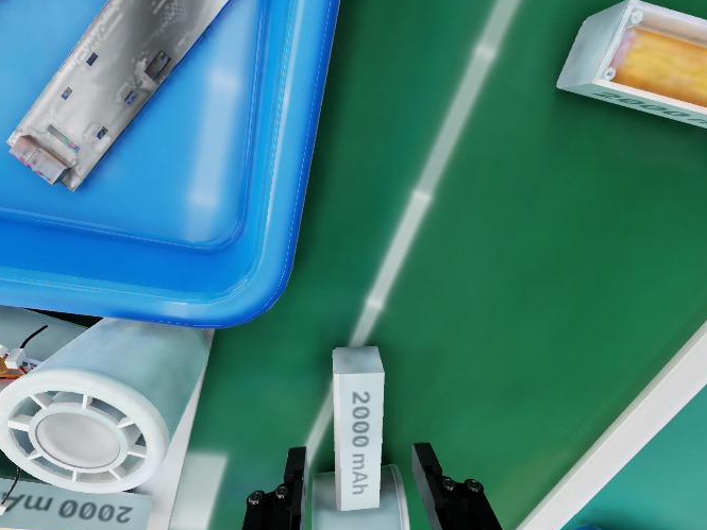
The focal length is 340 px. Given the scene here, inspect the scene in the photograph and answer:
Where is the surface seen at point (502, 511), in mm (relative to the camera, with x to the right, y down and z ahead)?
(133, 221, 299)

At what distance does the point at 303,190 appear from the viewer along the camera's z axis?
11.0 centimetres

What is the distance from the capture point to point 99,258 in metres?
0.122

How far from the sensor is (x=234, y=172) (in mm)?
130

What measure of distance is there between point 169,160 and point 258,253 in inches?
1.96

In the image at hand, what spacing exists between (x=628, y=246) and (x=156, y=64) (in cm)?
24.1

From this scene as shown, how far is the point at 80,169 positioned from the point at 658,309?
0.314m

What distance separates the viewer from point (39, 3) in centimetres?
10.3

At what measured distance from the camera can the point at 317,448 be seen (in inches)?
9.13

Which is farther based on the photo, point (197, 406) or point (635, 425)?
point (635, 425)

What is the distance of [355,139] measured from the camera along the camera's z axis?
15.2 centimetres

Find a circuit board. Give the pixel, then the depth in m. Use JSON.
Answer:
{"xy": [149, 4], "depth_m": 0.105}

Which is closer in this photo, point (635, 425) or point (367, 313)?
point (367, 313)

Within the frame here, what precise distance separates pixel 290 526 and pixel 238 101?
152 mm

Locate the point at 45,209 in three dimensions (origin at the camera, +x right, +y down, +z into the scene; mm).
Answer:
(-115, -20, 126)

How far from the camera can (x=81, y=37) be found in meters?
0.106

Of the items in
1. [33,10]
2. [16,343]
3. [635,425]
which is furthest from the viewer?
[635,425]

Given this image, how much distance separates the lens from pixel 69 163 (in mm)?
119
